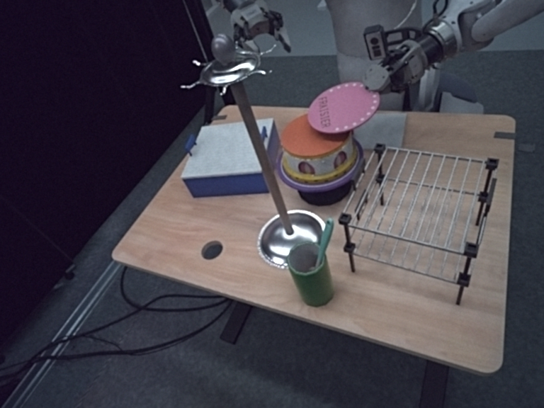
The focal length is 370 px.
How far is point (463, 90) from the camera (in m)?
1.372
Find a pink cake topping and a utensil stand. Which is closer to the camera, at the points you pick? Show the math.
Pink cake topping: at (324, 112), depth ~ 72.1 cm
Utensil stand: at (247, 61), depth ~ 47.5 cm
Depths: 47.5 < 72.1
Answer: utensil stand
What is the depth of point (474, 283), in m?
0.610
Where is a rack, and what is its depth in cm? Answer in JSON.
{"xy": [489, 163], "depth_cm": 57.4}
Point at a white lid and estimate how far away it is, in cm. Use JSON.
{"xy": [224, 146], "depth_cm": 90.6}
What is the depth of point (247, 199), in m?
0.875
